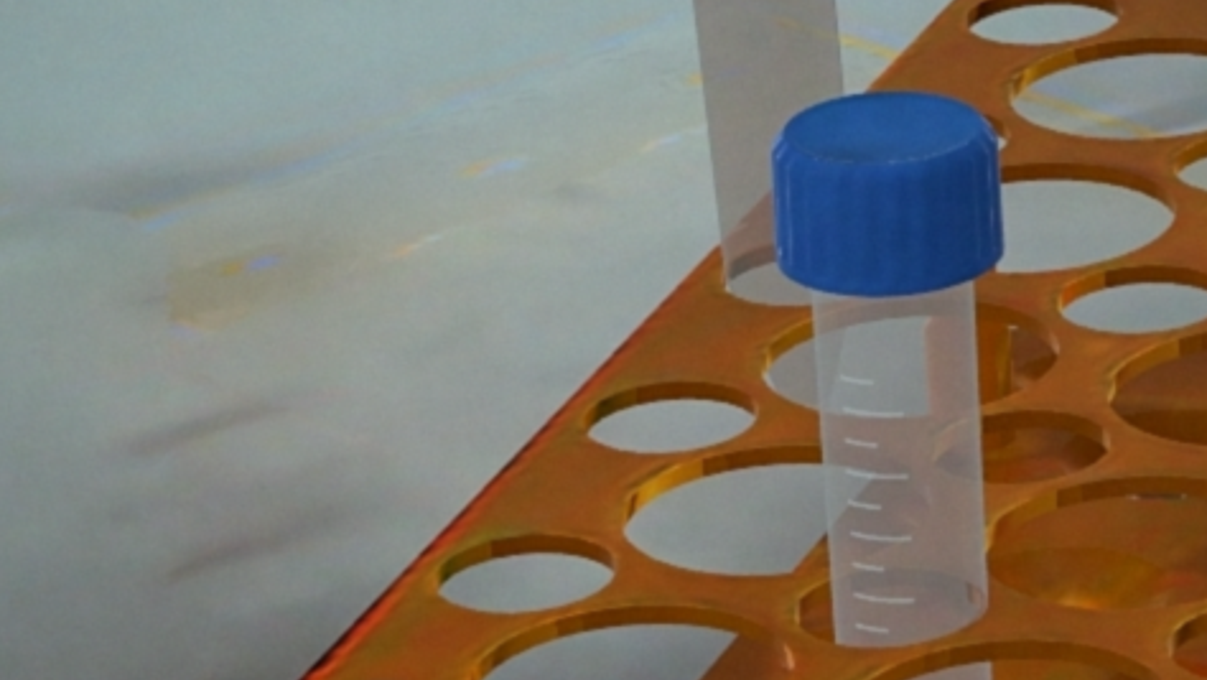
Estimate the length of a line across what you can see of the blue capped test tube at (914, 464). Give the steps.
Actual size ~ 1.5 cm
Edge pixels: (822, 469), (982, 461)
Apparent size = sqrt((982 - 822)**2 + (469 - 461)**2) = 160 px
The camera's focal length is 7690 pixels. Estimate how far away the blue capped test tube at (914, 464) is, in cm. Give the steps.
Depth = focal length * actual size / apparent size = 7690 * 1.5 / 160 = 72.1 cm
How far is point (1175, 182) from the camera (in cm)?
82.8
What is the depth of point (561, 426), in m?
0.780
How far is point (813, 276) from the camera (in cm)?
71.2
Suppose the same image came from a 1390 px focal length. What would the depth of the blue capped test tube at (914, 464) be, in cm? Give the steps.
Depth = focal length * actual size / apparent size = 1390 * 1.5 / 160 = 13.0 cm
